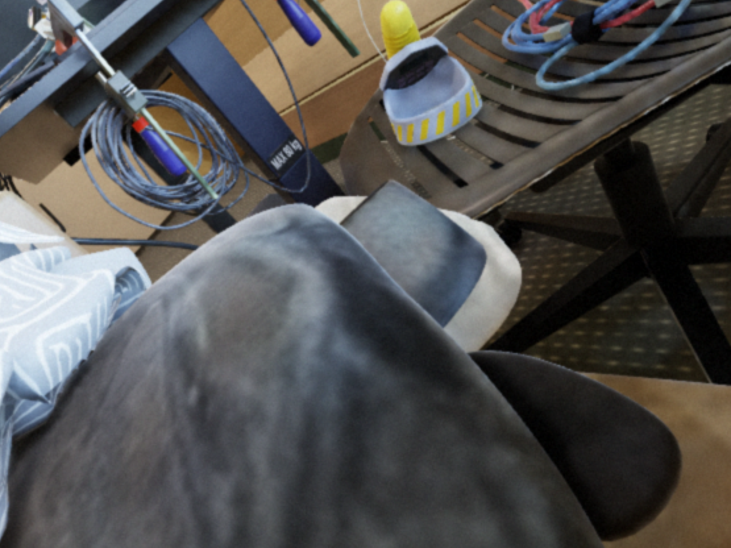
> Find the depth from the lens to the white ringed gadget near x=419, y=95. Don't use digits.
Forty-eight centimetres
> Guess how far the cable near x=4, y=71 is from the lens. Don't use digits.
Fifty-four centimetres
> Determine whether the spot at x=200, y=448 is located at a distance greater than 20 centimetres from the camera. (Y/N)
N
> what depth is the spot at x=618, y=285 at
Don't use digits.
Fifty-nine centimetres
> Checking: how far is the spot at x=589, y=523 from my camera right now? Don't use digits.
Ten centimetres
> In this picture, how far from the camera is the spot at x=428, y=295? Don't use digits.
Seventeen centimetres
